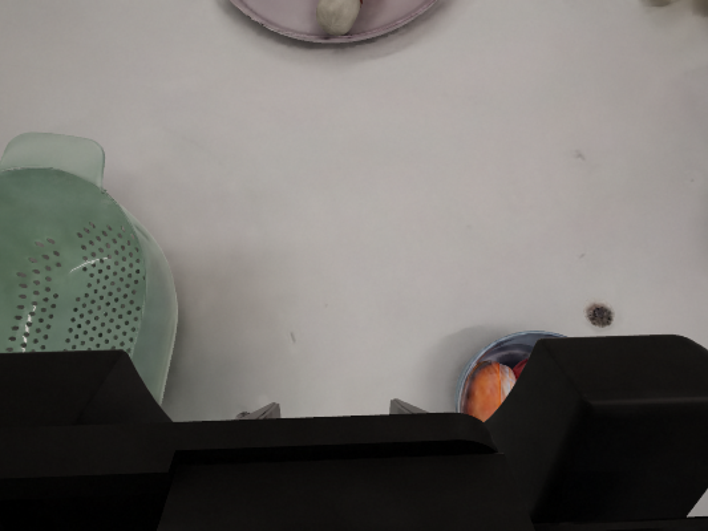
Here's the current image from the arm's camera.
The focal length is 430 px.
- Estimate how far from the lens pixel (566,442) is.
- Pixel (566,442) sits 4.7 centimeters from the camera.
- does pixel (80,315) exceed 86 centimeters in distance from the camera
- no
- What's the spatial distance between pixel (80,315) and pixel (112,461)?
- The actual distance between pixel (80,315) and pixel (112,461) is close to 40.0 centimeters.
- Q: distance between pixel (566,442) and pixel (71,272)?
- The distance from pixel (566,442) to pixel (71,272) is 42.5 centimeters.
- How far is pixel (112,461) from me, looking through this camera?
- From the lens, pixel (112,461) is about 3.6 centimeters away.
- What's the distance from my viewpoint to pixel (71,272)?
- Pixel (71,272) lies at roughly 37.2 centimeters from the camera.
